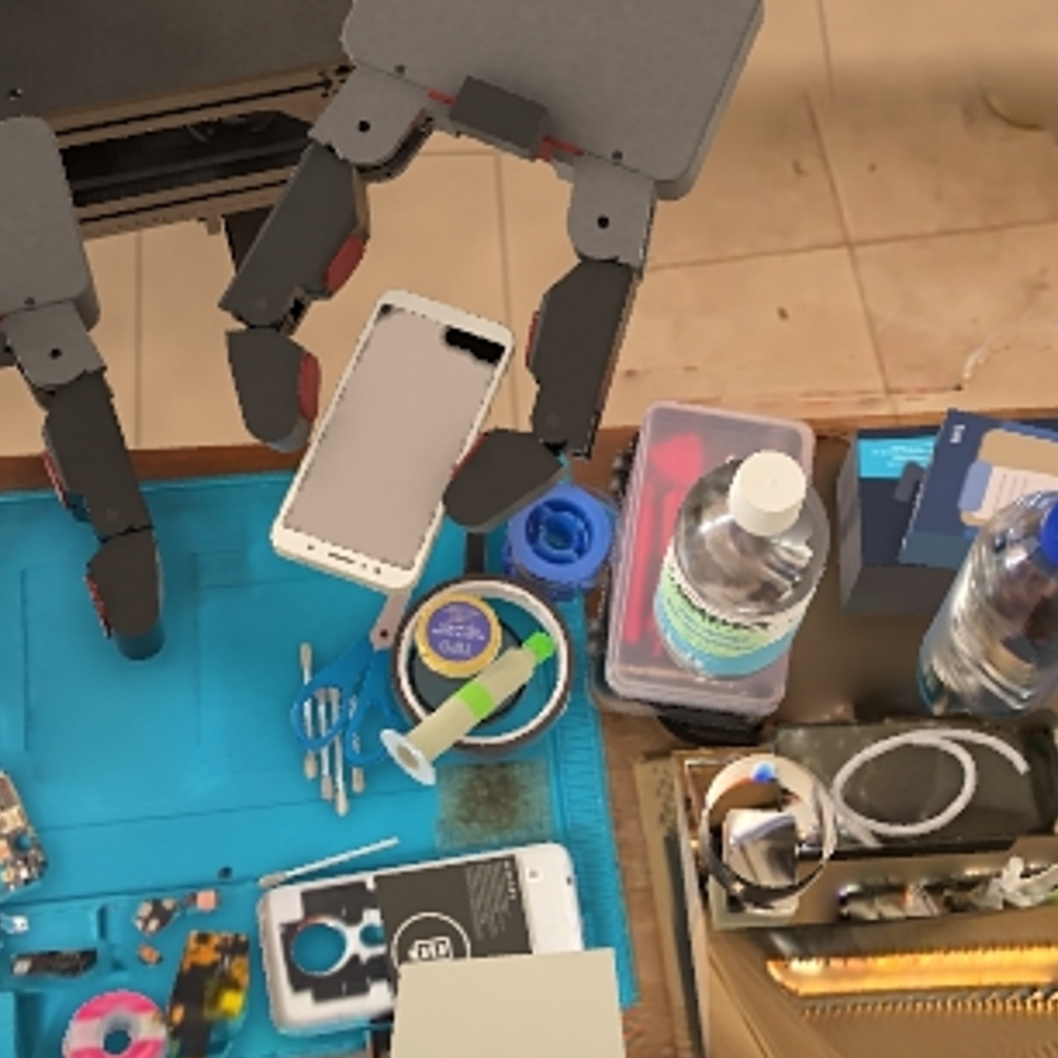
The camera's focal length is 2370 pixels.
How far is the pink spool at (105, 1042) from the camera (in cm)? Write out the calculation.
True span ≈ 4.7 cm
Edge pixels: (65, 1042), (168, 1042)
Span in pixels = 168 - 65 = 103 px
Depth = focal length * true span / span in pixels = 2370 * 4.7 / 103 = 108.1 cm
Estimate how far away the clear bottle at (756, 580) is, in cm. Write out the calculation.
True span ≈ 7.0 cm
Edge pixels: (667, 552), (811, 598)
Span in pixels = sqrt((811 - 667)^2 + (598 - 552)^2) = 151 px
Depth = focal length * true span / span in pixels = 2370 * 7.0 / 151 = 109.9 cm
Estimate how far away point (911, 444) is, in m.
1.231
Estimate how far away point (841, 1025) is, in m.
1.123
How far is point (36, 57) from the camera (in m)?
1.738
